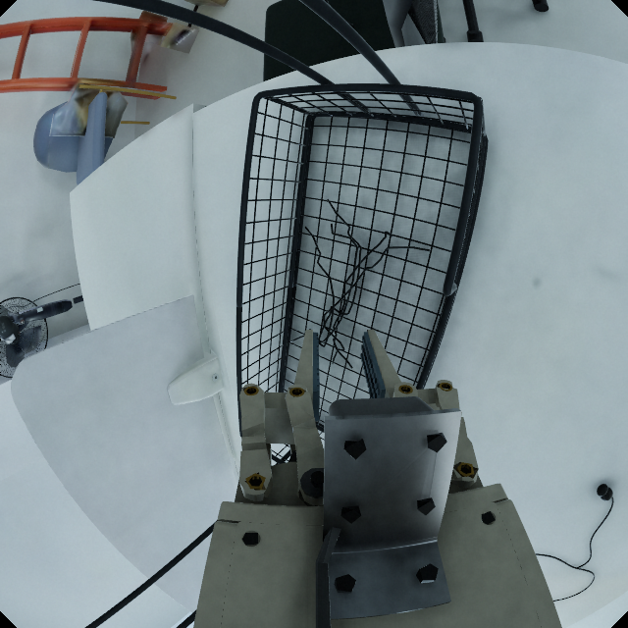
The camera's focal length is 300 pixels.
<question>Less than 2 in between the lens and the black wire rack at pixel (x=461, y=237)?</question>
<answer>Nope.</answer>
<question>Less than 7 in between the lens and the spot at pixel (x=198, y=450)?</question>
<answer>Nope.</answer>
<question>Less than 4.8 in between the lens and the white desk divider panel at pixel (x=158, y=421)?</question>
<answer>Nope.</answer>
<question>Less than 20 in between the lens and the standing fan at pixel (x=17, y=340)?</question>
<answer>Nope.</answer>
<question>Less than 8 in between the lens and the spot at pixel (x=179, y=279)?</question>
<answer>Nope.</answer>
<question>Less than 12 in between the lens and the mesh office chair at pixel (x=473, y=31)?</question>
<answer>Nope.</answer>
